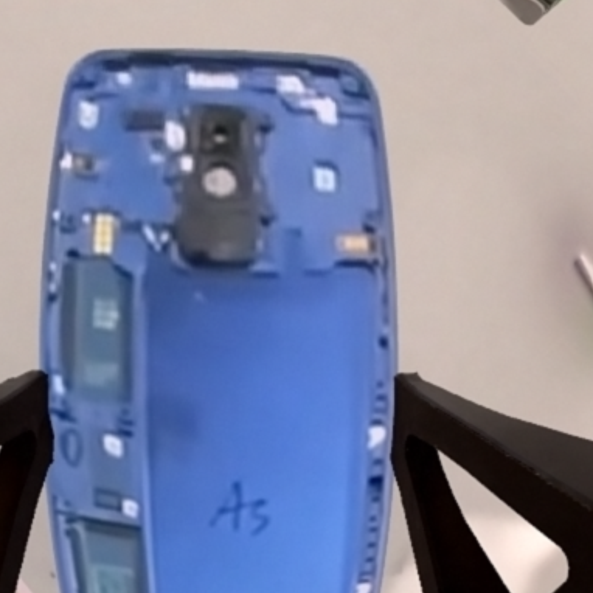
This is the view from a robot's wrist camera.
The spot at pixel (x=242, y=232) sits 88mm from the camera.
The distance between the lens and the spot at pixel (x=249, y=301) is 88mm.
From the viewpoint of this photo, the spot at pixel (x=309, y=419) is 88mm away.
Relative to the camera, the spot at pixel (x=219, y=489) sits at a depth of 85mm.
